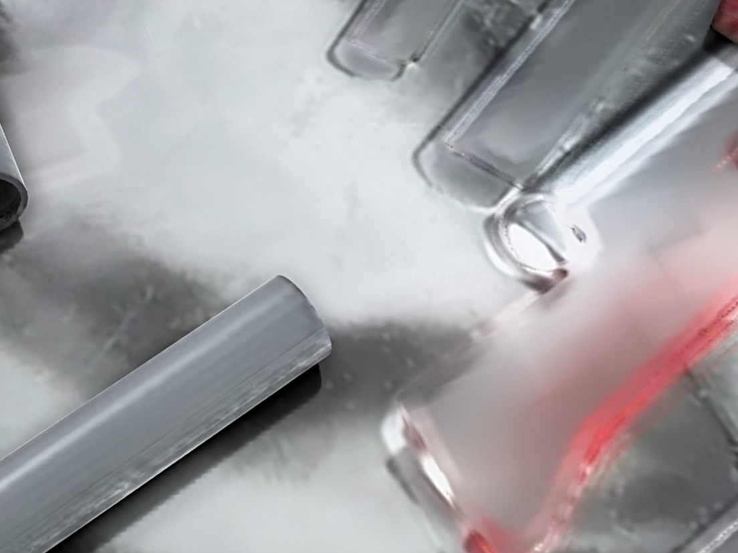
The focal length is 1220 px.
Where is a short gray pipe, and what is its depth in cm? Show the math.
Location: (206, 364)
Endpoints: (108, 387), (165, 469)
Size in pixels = √((165 − 108)² + (469 − 387)²) = 100 px
Real size ≈ 2.2 cm
Depth = focal length × real size / size in pixels = 1220 × 2.2 / 100 = 26.8 cm
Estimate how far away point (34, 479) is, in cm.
25.2
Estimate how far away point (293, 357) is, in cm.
27.0
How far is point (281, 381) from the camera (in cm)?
27.2
